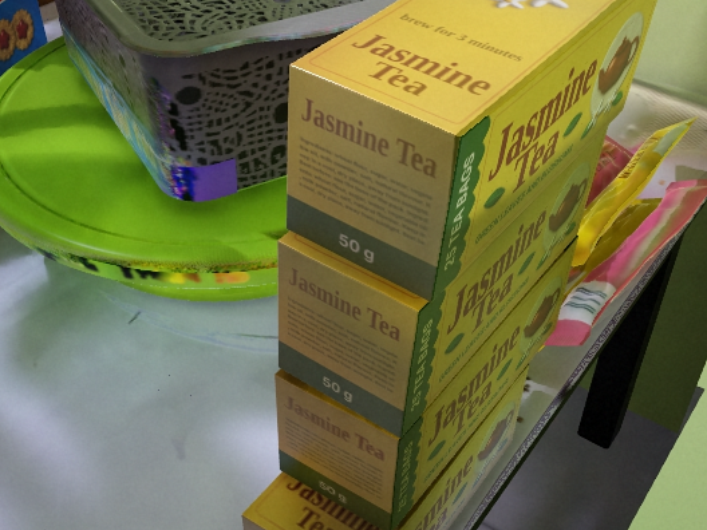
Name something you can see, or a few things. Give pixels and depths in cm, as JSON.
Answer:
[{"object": "yellow wrapped wafer", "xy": [631, 178], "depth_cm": 53.8}, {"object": "tea box", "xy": [390, 159], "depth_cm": 23.5}]

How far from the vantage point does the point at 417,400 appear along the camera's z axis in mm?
291

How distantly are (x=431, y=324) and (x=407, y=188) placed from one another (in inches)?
2.01

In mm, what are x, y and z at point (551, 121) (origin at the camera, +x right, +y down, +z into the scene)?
(61, -44, 270)

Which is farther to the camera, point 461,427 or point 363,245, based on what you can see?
point 461,427

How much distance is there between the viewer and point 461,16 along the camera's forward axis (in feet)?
0.875

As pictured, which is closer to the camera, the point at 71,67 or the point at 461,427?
the point at 461,427

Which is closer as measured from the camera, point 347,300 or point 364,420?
point 347,300

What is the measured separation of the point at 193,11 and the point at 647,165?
0.291 meters

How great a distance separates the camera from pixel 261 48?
16.47 inches

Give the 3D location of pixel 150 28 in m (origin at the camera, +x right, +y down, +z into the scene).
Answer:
(-0.099, -0.115, 0.433)

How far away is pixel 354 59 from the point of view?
244 mm

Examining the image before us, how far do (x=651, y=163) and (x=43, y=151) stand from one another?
369 mm

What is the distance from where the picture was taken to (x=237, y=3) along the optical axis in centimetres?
45.6

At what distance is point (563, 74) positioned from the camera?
26.0cm

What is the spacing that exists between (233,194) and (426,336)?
0.800 ft

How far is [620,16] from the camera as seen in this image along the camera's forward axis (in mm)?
282

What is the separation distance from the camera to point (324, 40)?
43.4cm
